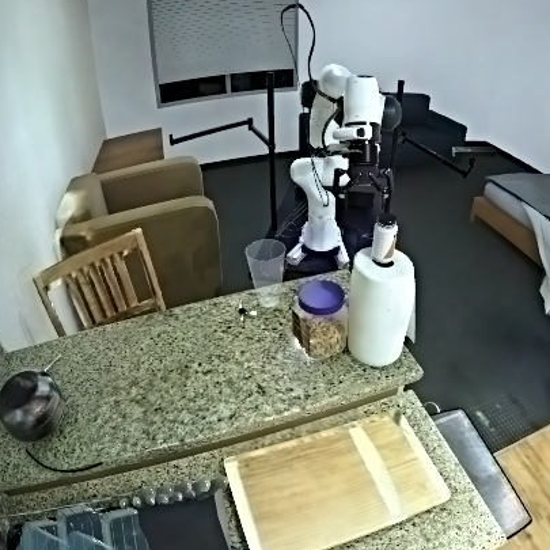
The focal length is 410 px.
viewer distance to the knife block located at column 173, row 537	26.5 in
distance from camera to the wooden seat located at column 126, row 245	60.6 in
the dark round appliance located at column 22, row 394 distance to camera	33.5 in
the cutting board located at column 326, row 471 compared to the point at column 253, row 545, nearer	the point at column 253, row 545
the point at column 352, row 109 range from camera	36.9 in
